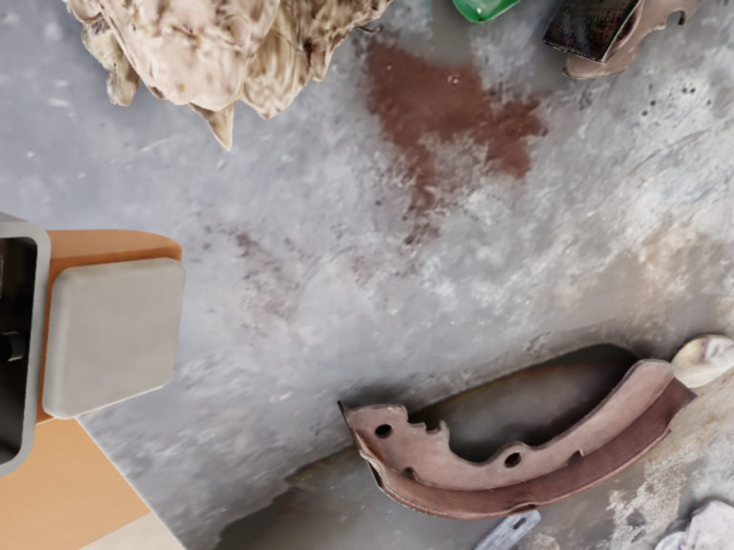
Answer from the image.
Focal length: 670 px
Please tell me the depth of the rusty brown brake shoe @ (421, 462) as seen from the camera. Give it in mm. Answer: 351 mm.
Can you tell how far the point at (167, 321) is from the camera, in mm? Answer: 111 mm.
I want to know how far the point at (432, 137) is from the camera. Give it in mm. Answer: 287 mm.
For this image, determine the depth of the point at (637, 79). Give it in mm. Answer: 306 mm.
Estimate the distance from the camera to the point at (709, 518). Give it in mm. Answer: 484 mm.
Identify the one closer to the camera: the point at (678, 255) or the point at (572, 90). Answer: The point at (572, 90).
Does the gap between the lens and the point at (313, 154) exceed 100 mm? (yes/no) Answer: Yes.
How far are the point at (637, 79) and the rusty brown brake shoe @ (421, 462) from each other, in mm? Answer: 215 mm.
